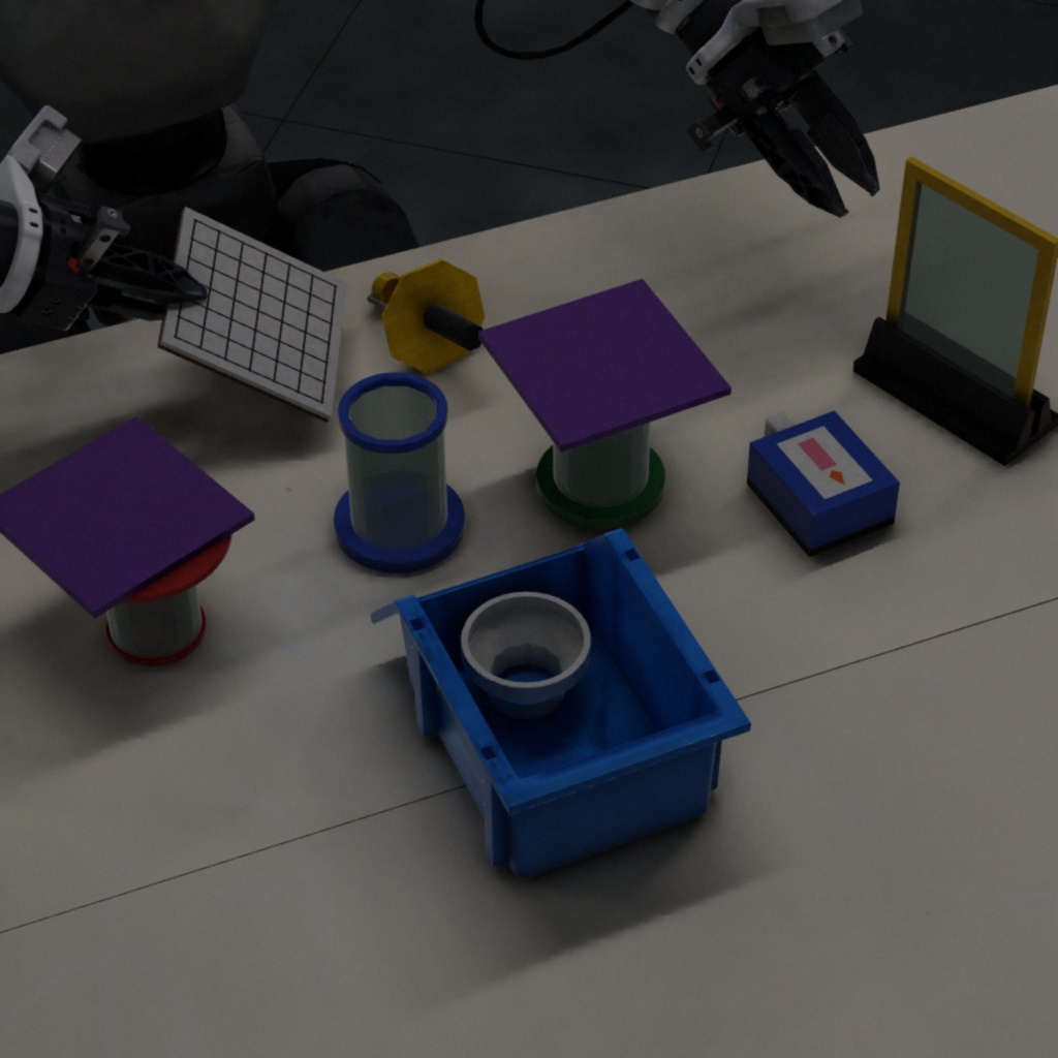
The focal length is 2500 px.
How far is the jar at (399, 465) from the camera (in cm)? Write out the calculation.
Real size ≈ 10.6 cm
Edge pixels: (399, 371), (399, 573)
Size in the image = 573 - 371 = 202 px
Depth = focal length * real size / size in the image = 2500 * 10.6 / 202 = 131.2 cm
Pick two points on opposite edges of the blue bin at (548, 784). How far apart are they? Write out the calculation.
Real size ≈ 13.4 cm
Edge pixels: (448, 751), (697, 642)
Size in the image = sqrt((697 - 448)^2 + (751 - 642)^2) = 272 px
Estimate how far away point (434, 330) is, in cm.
140.5
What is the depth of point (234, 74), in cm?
152.1
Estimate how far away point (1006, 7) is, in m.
3.017
